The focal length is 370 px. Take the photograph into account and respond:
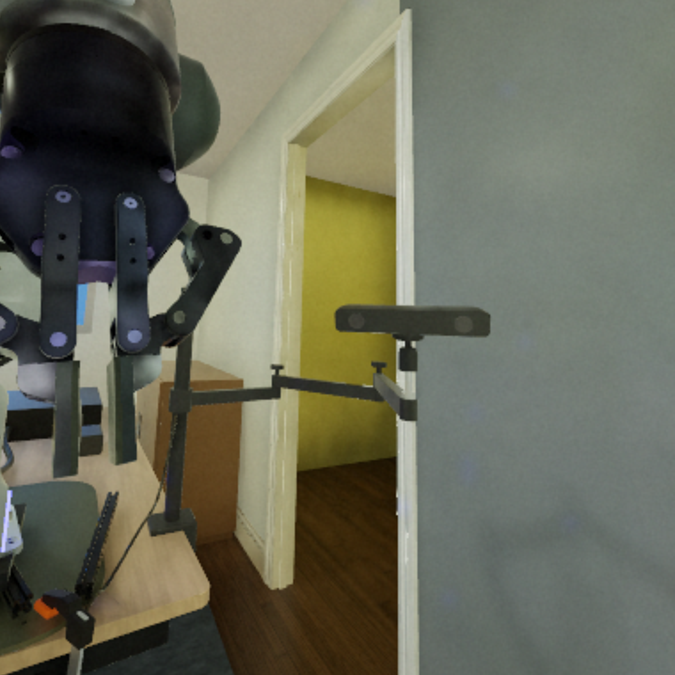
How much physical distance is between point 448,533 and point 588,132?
903 mm

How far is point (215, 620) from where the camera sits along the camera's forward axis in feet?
5.20

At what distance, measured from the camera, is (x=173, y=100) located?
0.18 m

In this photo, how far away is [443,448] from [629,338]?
1.540 feet

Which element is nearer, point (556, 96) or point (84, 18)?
point (84, 18)

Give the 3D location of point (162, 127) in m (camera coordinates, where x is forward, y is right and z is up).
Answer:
(0.145, -0.083, 0.099)

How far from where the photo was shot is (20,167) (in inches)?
4.69

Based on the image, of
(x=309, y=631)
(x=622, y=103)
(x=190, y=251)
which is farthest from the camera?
(x=309, y=631)

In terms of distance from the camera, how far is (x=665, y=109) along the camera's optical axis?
2.056ft

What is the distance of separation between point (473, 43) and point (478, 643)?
4.477ft

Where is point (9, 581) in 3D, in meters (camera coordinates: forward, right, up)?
(0.475, -0.429, -0.300)

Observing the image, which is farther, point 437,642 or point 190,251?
point 437,642

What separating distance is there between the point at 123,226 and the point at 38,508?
0.81 m

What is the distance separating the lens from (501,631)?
927 mm

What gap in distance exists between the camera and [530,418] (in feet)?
2.77

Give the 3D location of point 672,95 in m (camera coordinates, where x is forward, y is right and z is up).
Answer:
(0.618, 0.511, 0.400)

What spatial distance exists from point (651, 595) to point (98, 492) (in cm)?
96.2

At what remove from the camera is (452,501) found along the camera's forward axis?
3.305ft

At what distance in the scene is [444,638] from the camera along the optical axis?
104.5 centimetres

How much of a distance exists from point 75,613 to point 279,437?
4.367 feet

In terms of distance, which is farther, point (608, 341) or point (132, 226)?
point (608, 341)

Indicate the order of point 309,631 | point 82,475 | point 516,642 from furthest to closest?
point 309,631, point 516,642, point 82,475

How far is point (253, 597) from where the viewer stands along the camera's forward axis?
1.74 meters
